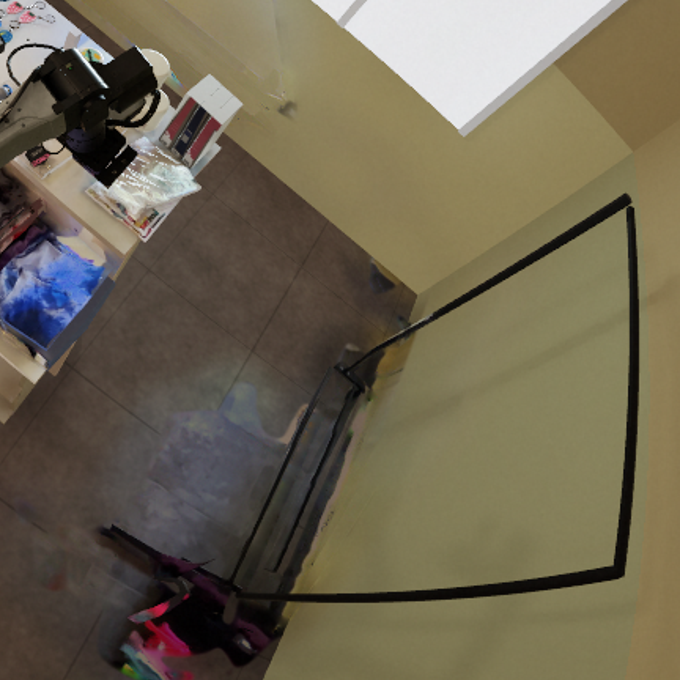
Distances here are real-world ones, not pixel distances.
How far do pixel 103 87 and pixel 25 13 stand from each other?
36.47 inches

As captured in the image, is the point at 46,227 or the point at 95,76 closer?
the point at 95,76

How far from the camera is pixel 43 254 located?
4.287ft

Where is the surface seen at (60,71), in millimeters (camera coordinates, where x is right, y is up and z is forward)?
(-302, 277, 536)

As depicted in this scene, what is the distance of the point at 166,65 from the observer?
1167 mm

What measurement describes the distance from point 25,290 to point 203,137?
0.562 meters

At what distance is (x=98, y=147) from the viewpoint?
2.355 ft

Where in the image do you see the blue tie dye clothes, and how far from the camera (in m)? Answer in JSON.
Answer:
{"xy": [59, 307], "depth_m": 1.294}

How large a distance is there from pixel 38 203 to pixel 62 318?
0.978ft

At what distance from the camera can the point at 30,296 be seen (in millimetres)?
1270

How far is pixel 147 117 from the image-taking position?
681mm

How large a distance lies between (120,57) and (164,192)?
0.606m

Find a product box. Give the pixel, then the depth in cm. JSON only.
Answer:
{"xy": [191, 98], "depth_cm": 114.2}

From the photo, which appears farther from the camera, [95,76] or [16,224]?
[16,224]

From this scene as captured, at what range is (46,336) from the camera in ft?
4.122

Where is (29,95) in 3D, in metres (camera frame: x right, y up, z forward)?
(-0.328, 0.245, 0.521)

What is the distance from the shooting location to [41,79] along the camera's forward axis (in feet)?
1.732

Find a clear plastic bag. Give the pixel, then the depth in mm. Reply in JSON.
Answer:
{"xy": [145, 184], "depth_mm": 1177}

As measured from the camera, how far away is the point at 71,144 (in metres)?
0.685

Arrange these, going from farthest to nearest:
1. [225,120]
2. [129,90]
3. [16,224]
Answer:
[16,224] > [225,120] > [129,90]
